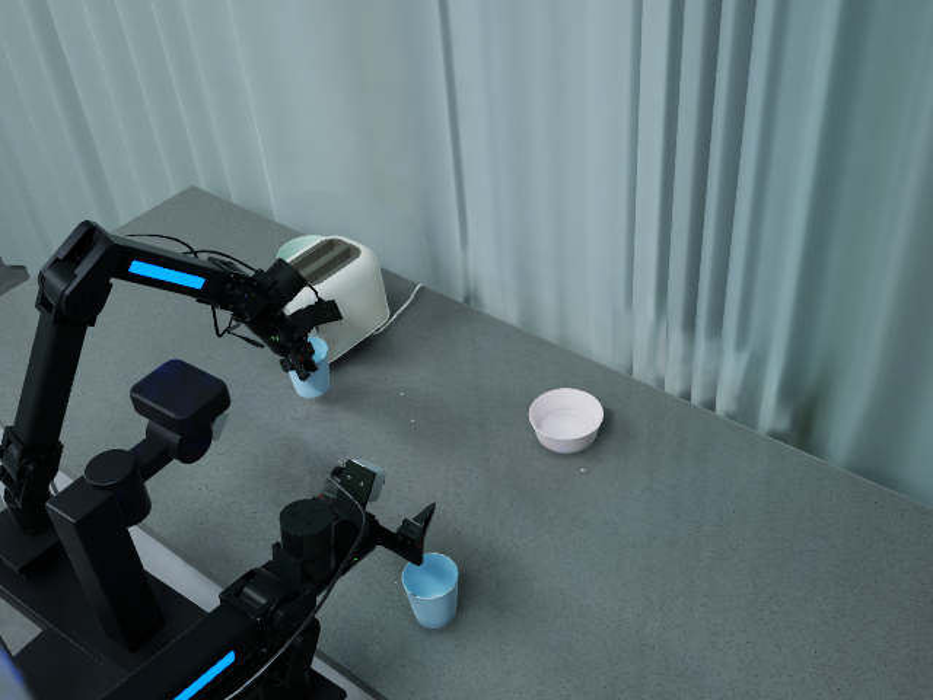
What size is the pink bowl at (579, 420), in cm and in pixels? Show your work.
Real size ≈ 11.9 cm
Edge pixels: (530, 420), (602, 420)
Size in the image = 602 − 530 = 72 px
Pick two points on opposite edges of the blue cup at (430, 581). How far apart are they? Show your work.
Real size ≈ 10.5 cm
Edge pixels: (430, 553), (430, 628)
Size in the image = 628 − 553 = 75 px
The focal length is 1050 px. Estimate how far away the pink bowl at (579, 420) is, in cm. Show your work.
Depth = focal length × real size / size in the image = 1050 × 11.9 / 72 = 173.5 cm
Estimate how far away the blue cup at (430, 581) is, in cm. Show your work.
Depth = focal length × real size / size in the image = 1050 × 10.5 / 75 = 147.0 cm
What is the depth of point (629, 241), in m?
1.735
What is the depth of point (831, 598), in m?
1.482
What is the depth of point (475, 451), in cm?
175.7
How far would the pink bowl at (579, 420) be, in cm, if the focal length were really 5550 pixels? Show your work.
Depth = focal length × real size / size in the image = 5550 × 11.9 / 72 = 917.3 cm
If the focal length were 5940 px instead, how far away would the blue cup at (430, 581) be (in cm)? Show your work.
Depth = focal length × real size / size in the image = 5940 × 10.5 / 75 = 831.6 cm
